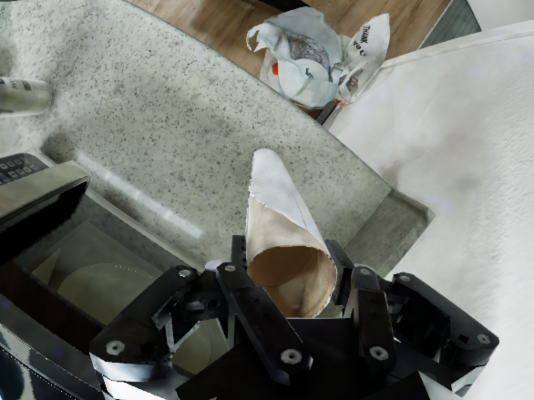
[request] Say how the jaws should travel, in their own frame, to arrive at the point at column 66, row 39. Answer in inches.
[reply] left: 11.1 inches, then up: 8.5 inches, then forward: 9.7 inches
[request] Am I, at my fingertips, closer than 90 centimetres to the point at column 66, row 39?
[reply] yes
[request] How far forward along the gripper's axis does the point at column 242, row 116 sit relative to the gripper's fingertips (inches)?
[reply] ~9.6 inches
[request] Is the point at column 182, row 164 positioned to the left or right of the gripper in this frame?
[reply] left
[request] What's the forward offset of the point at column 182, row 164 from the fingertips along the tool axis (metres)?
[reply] ~0.245 metres
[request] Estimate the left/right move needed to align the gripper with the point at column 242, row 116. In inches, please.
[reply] left: 0.9 inches
